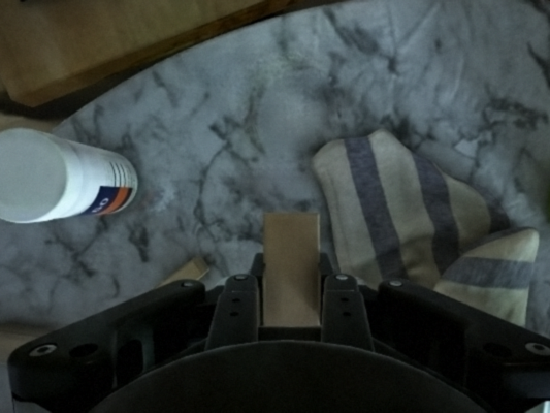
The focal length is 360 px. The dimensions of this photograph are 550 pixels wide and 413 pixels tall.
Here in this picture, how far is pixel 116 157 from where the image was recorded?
261mm

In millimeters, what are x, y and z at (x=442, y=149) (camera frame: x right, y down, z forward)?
(134, -46, 277)

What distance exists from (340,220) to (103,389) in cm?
20.7

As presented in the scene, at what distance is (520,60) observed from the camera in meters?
0.27

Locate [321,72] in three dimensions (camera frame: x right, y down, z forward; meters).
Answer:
(0.037, -0.105, 0.278)

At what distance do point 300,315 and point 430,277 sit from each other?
0.544 ft

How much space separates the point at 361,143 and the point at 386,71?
6.6 cm

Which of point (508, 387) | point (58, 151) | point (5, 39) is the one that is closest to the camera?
point (508, 387)

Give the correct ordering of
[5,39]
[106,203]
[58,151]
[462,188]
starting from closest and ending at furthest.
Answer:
1. [58,151]
2. [106,203]
3. [462,188]
4. [5,39]

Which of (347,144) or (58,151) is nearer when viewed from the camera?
(58,151)

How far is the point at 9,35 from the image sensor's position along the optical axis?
0.31 metres

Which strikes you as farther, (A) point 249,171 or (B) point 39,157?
(A) point 249,171

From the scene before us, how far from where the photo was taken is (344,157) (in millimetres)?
265

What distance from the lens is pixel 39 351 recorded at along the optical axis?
0.09 meters

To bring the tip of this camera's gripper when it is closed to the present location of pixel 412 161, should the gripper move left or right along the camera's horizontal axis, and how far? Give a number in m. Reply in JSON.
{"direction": "right", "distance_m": 0.095}

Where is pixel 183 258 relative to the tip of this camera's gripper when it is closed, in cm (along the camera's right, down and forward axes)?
(-8.1, 0.8, 10.8)

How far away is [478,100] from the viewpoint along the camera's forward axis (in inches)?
10.84

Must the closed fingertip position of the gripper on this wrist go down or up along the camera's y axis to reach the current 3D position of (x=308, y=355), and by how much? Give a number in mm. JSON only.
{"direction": "up", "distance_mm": 16}

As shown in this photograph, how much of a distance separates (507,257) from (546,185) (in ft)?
0.29

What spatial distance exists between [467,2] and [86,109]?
0.31 m

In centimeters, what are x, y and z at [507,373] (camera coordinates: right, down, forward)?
(5.1, 3.6, 7.5)

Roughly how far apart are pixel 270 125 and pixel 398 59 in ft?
0.37

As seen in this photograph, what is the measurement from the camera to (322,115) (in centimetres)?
27.9

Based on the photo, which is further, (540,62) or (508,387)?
(540,62)

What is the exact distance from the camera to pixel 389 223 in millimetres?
264

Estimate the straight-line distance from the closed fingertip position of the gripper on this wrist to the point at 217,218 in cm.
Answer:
12.2

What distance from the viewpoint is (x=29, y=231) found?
28.8 cm
